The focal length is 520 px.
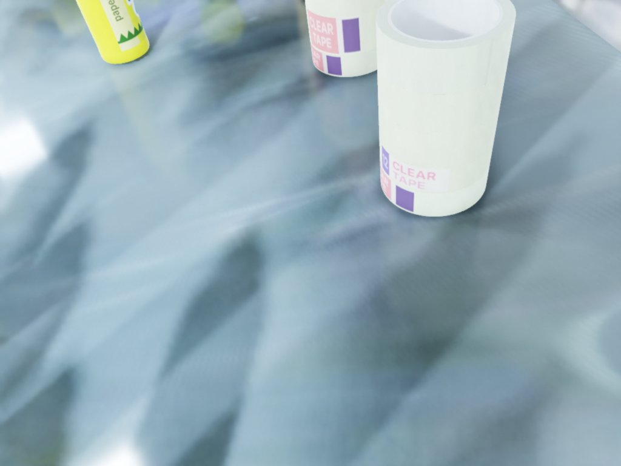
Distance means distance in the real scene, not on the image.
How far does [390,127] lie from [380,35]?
0.114 ft

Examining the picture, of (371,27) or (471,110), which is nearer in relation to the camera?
(471,110)

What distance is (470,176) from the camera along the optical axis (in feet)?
0.677

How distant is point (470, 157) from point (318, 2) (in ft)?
0.424

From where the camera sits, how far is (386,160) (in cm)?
21.5

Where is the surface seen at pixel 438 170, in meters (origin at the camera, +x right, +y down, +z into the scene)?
(0.049, -0.024, 0.200)

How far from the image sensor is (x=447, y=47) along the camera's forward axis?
16.3cm

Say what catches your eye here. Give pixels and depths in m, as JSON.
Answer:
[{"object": "glue bottle", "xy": [113, 16], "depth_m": 0.316}]

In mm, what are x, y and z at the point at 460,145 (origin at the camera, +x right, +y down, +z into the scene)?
(55, -32, 192)

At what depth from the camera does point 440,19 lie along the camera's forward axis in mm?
198

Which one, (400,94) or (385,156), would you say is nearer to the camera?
(400,94)

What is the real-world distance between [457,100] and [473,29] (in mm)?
37

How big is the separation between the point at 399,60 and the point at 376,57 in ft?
0.413

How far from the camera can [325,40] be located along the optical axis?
285 mm

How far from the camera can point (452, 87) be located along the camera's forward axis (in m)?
0.173

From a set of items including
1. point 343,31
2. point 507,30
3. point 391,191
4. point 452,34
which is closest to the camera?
point 507,30

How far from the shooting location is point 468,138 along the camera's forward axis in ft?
0.625

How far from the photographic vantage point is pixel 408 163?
203 millimetres
